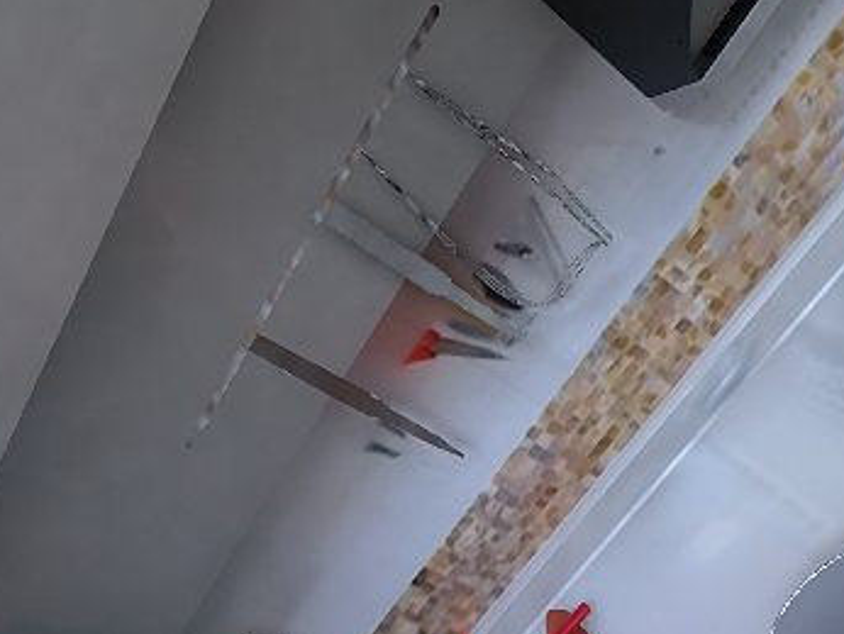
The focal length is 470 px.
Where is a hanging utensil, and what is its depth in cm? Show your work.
Pixel: (425, 274)
Endpoints: (326, 208), (528, 343)
Size in the image = √((528 - 326)² + (343 - 208)²) = 243 px
Real size ≈ 27.8 cm
Depth = focal length × real size / size in the image = 470 × 27.8 / 243 = 53.8 cm
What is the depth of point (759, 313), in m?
0.598
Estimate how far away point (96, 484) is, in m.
0.589
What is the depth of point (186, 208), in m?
0.498
